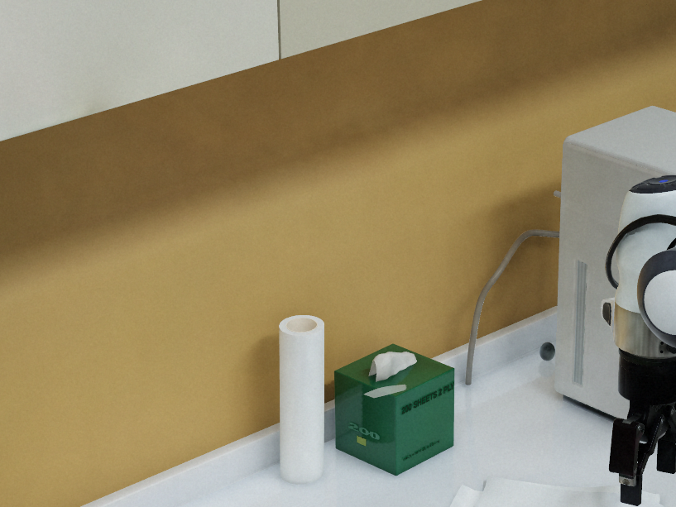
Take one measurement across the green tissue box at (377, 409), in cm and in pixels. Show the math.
Physical span ≈ 15.8 cm
Endpoints: (335, 409), (454, 409)
Span in the image = 454 − 335 = 119 px
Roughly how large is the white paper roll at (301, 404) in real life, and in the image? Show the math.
Physical span ≈ 22.4 cm
Endpoints: (301, 315), (301, 484)
Span in the image = 484 − 315 = 169 px
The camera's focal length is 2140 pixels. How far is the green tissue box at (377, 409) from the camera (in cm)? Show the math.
Depth = focal length × physical span ÷ span in the image = 2140 × 15.8 ÷ 119 = 284.1 cm
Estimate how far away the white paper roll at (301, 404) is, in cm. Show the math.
Depth = focal length × physical span ÷ span in the image = 2140 × 22.4 ÷ 169 = 283.6 cm
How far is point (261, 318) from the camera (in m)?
2.761
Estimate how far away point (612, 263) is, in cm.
281.5
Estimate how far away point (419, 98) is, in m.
2.814
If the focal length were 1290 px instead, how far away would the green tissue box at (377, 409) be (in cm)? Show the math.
Depth = focal length × physical span ÷ span in the image = 1290 × 15.8 ÷ 119 = 171.3 cm
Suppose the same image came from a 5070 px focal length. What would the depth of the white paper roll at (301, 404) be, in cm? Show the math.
Depth = focal length × physical span ÷ span in the image = 5070 × 22.4 ÷ 169 = 672.0 cm
